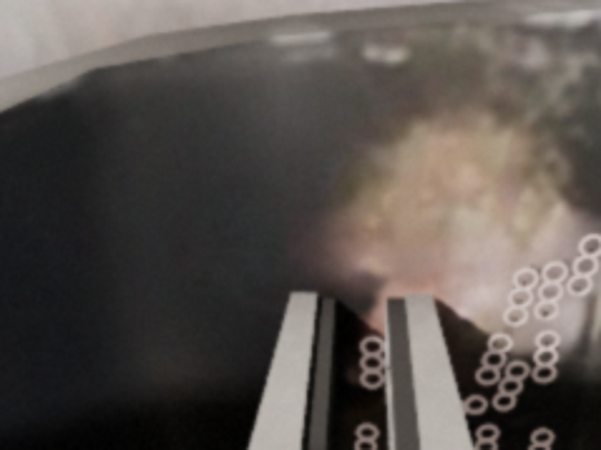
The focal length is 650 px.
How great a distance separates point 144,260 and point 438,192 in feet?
0.144

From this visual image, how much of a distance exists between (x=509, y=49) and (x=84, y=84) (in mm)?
54

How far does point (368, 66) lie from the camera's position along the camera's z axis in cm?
8.5

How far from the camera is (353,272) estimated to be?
10.0 cm

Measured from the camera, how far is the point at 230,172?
0.304 ft

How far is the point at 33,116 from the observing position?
0.265ft

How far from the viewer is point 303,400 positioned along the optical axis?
81 millimetres

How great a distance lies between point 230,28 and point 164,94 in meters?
0.016

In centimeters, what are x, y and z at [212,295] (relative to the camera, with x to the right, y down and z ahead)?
(-1.3, 1.1, 10.1)

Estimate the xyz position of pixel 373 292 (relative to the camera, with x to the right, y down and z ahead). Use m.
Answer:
(0.012, 0.011, 0.101)

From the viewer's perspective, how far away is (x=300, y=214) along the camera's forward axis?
9.6 centimetres

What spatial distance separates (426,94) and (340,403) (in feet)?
0.183

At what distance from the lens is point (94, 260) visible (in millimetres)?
93

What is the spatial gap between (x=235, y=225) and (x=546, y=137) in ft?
0.150

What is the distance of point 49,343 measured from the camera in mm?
93

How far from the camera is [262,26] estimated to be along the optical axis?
0.307ft

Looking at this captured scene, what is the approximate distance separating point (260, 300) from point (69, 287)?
2.7 centimetres

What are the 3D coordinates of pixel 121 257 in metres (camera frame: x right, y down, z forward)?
(-0.025, 0.005, 0.096)
